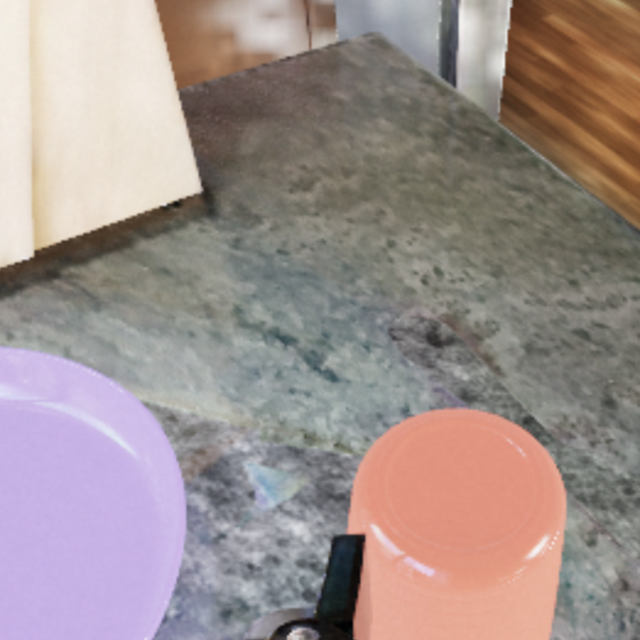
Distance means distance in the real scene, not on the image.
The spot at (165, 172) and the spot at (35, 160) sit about 5.8cm from each other.
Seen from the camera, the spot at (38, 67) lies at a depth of 34.5cm.
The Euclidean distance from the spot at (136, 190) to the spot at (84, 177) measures 2.5cm.
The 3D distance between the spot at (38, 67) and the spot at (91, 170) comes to 4.7cm.
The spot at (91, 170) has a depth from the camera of 37.8cm.
